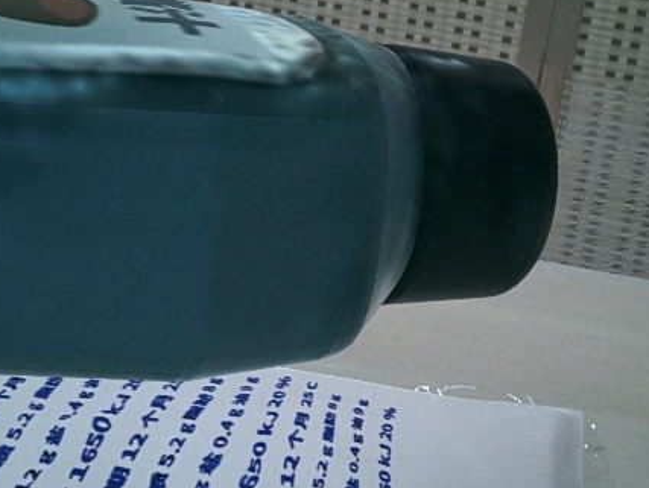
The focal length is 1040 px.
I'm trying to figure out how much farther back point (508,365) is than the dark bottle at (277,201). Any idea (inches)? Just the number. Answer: 12.5
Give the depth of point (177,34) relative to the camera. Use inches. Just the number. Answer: 4.4
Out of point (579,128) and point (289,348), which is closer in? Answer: point (289,348)
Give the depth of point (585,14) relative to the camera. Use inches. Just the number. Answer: 48.0
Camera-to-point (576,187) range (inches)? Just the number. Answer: 50.1
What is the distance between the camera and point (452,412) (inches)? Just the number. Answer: 11.9
